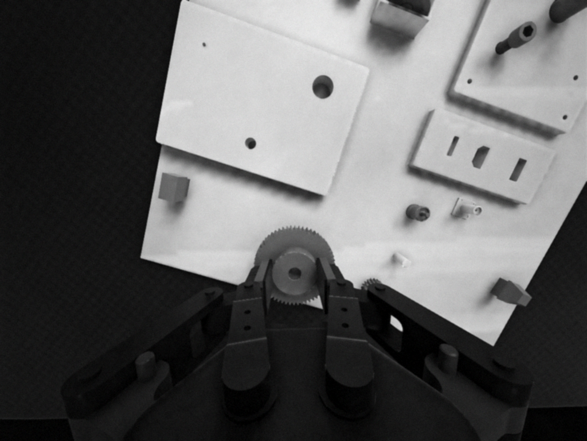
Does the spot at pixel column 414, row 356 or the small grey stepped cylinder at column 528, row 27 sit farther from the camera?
Looks like the small grey stepped cylinder at column 528, row 27.
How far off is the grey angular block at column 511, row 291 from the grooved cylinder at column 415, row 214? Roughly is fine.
Roughly 12 centimeters in a straight line.
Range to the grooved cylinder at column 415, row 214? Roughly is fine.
Roughly 18 centimeters.
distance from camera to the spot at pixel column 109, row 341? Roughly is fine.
It's 23 centimeters away.
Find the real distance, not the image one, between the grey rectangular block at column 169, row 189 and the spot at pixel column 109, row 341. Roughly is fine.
I'd say 20 centimeters.
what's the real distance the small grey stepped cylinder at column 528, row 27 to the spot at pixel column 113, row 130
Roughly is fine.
My estimate is 34 centimeters.
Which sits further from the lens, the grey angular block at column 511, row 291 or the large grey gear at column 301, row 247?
The grey angular block.
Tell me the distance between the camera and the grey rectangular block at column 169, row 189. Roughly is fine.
About 17 centimeters from the camera.
